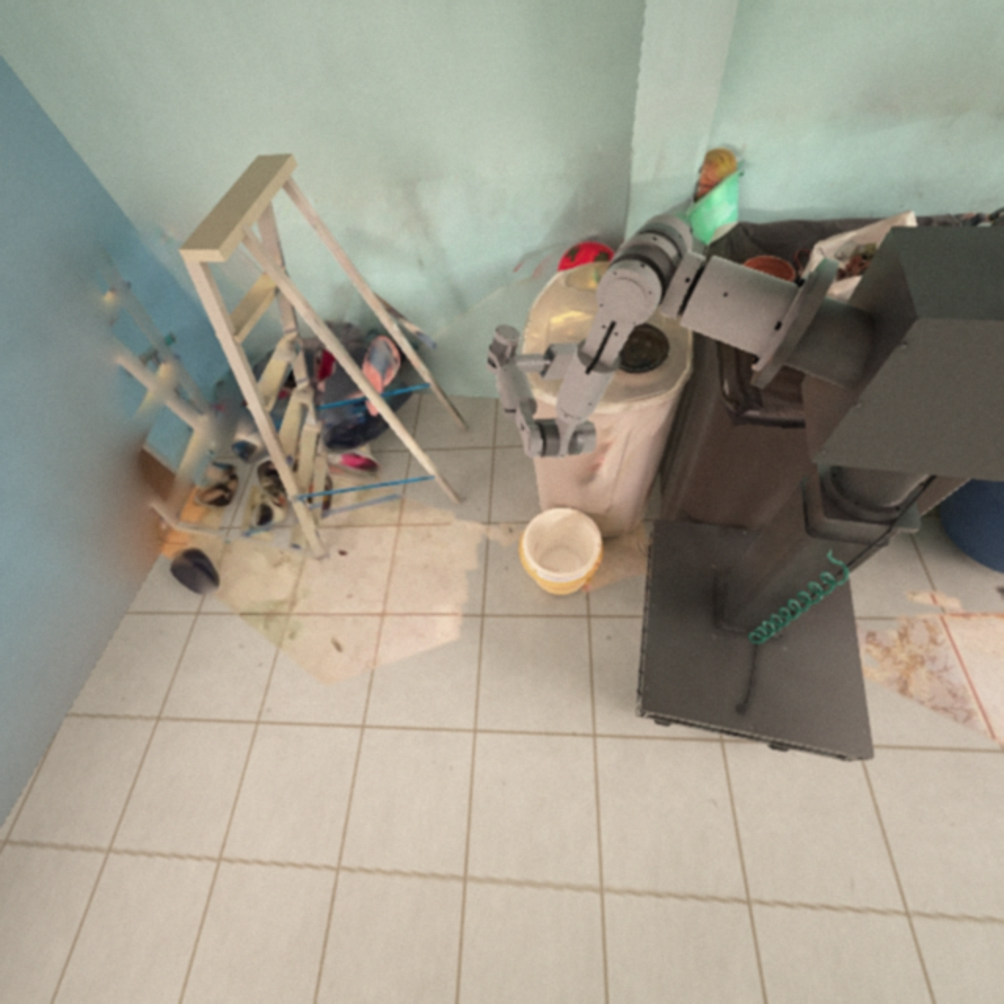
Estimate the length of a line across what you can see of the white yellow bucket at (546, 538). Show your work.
Real size ≈ 28.9 cm
Edges: (522, 545), (600, 545)
Size in the image = 600 - 522 = 78 px
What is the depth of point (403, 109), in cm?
147.3
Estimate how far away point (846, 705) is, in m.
1.256
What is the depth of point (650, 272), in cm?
61.9
